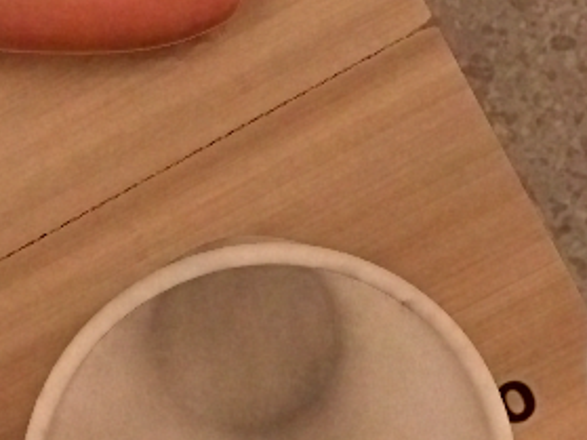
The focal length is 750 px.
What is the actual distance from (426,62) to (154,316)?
0.113m

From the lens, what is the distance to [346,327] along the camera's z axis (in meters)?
0.229

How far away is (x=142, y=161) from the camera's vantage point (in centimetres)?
22.7

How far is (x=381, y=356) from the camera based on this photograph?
0.200 meters

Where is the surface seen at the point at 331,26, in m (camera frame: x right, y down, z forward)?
(0.011, -0.059, 0.229)

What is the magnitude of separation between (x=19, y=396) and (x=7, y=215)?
57 millimetres

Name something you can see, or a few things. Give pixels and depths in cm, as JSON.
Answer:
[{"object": "reddish-orange tapered cylinder", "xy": [116, 5], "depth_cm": 19.2}]

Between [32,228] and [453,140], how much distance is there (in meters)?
0.132

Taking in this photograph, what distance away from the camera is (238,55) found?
227mm

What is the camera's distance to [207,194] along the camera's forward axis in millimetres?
231

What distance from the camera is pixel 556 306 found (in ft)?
0.809

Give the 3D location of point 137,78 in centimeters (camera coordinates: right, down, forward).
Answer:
(-4.8, -4.3, 22.4)

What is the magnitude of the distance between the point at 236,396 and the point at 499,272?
89mm

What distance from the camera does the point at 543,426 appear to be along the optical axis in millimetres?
251

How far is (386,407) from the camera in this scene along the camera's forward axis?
19.7cm
